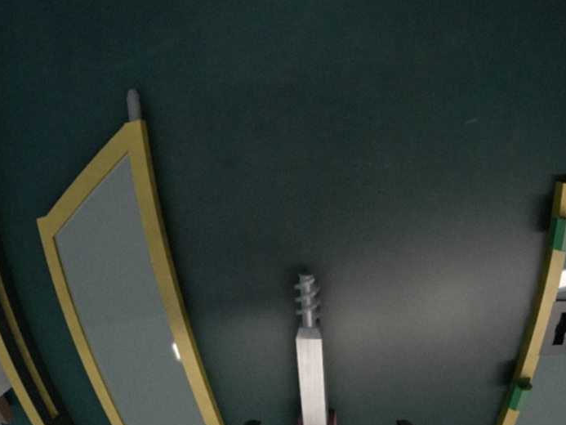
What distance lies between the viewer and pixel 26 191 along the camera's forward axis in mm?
157

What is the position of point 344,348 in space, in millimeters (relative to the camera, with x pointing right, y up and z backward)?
(24, -55, -142)

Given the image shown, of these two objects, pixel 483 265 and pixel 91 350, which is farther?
pixel 91 350

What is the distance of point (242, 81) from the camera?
130 mm

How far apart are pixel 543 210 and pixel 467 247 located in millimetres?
35

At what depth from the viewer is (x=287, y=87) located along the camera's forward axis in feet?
0.418

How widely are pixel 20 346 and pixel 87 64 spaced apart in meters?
0.156

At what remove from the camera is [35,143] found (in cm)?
15.1

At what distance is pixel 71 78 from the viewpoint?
5.59 inches

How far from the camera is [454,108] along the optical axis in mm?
118

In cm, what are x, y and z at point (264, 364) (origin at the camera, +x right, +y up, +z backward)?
(-0.9, -6.4, -15.0)

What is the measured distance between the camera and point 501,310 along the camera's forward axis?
12.7 cm

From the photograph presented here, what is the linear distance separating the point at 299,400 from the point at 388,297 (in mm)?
63

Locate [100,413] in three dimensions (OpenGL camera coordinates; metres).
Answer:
(-0.109, -0.113, -0.177)

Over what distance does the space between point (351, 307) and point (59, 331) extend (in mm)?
154

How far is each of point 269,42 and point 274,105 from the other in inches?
0.93

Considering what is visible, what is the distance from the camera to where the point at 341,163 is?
0.423 feet

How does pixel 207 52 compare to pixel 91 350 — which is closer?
pixel 207 52

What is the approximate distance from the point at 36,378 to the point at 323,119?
210 mm

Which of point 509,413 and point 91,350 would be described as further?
point 91,350

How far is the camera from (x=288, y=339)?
145 mm
